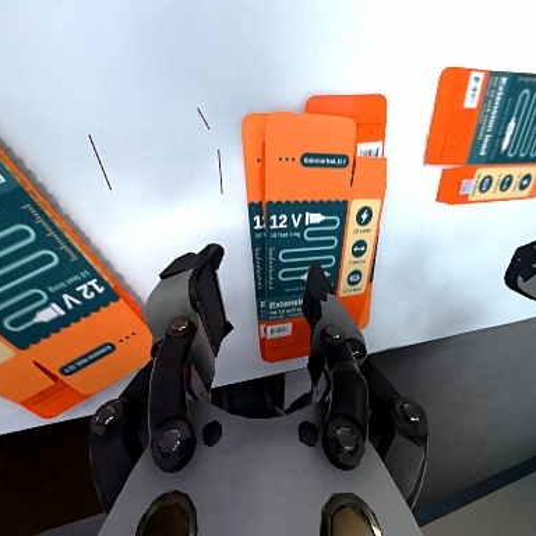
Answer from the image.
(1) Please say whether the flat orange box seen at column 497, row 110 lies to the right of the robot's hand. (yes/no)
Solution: yes
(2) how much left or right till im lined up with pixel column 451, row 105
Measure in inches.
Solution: 8.6in to the right
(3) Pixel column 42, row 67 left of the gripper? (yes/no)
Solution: yes
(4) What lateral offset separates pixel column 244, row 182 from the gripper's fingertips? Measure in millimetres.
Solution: 22mm to the left
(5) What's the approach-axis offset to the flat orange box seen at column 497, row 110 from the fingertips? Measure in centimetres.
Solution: 23.5cm
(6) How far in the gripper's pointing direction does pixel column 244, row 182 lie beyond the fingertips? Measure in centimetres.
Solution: 12.8cm
